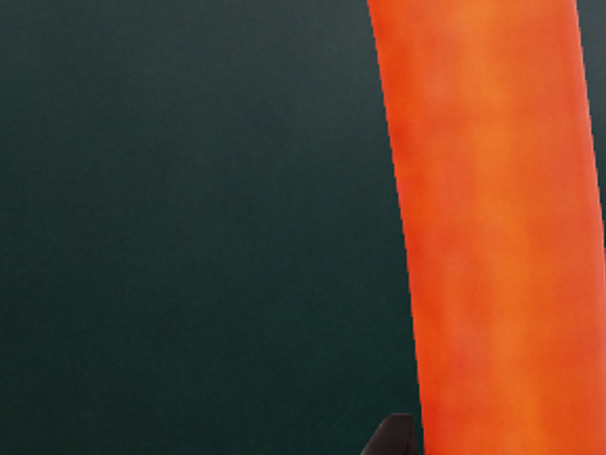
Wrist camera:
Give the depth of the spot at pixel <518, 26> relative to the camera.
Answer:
7.5 centimetres
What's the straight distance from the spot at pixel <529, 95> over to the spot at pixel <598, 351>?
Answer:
2.5 centimetres
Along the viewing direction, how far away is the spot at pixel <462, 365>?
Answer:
8.2 centimetres
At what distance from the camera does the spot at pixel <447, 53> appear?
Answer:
7.6 centimetres
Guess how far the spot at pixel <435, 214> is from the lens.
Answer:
8.0 centimetres
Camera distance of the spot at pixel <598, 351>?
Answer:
8.2 centimetres
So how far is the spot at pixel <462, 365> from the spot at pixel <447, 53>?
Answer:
2.7 centimetres
